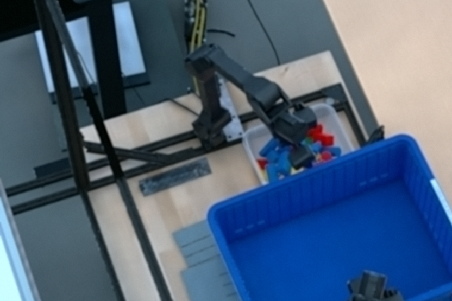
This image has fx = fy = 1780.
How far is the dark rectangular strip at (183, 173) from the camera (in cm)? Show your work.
Real span ≈ 19.3 cm
Opposite edges: (140, 189), (209, 165)
Span in pixels = sqrt((209 - 140)^2 + (189 - 165)^2) = 73 px
Distance = focal length * real span / span in pixels = 1780 * 19.3 / 73 = 470.6 cm
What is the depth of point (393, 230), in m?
4.611
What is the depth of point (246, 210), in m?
4.485
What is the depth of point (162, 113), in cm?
479.0
